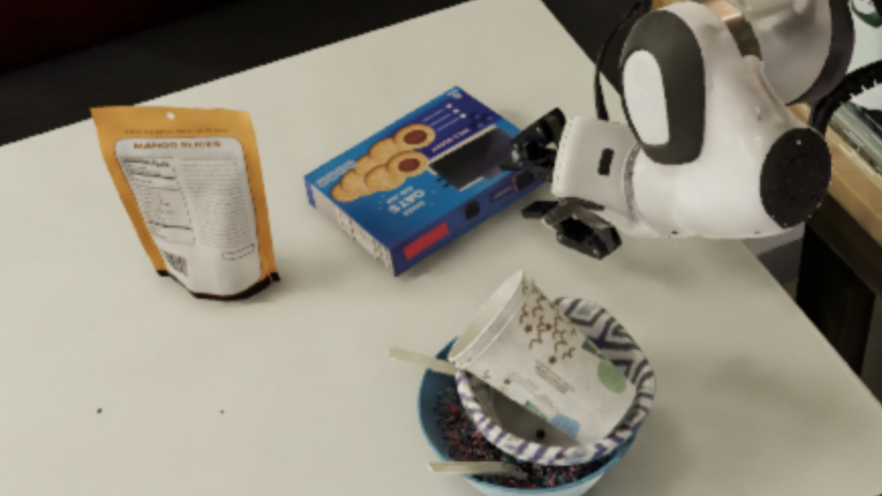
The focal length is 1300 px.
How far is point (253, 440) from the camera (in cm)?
111.6
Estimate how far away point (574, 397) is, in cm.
96.5
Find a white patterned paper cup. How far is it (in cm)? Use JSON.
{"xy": [549, 368], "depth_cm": 96.1}
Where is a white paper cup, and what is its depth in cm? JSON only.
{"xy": [492, 310], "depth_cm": 103.5}
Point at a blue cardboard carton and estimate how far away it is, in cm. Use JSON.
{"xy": [417, 165], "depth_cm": 127.2}
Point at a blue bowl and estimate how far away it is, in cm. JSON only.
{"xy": [509, 494], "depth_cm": 98.2}
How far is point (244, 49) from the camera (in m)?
1.94
